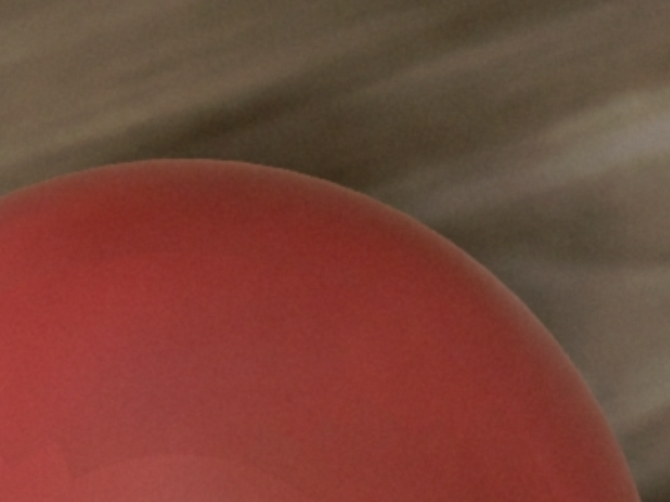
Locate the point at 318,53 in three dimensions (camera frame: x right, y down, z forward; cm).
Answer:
(-0.2, -2.4, 15.9)

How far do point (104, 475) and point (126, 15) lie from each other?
0.091 m

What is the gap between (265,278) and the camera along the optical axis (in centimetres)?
8.7

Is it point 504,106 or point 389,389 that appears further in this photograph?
point 504,106

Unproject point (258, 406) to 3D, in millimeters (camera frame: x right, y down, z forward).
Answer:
(-5, 10, 81)

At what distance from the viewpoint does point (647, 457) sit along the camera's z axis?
0.155 m

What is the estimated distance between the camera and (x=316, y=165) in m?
0.157

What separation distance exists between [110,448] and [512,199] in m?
0.088

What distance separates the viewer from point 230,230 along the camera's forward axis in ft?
0.294

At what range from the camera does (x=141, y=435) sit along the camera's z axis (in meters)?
0.079

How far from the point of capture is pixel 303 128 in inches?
6.20

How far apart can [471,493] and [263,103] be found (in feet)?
0.273

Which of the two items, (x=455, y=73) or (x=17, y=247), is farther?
(x=455, y=73)

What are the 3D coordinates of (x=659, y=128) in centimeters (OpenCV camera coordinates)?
(3.9, -1.5, 16.1)

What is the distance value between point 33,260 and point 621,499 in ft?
0.145

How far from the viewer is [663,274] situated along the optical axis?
0.159m

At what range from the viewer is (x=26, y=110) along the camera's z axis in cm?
15.5

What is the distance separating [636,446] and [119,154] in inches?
2.74

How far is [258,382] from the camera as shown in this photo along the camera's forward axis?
0.268ft

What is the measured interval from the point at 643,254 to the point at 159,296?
0.088 meters
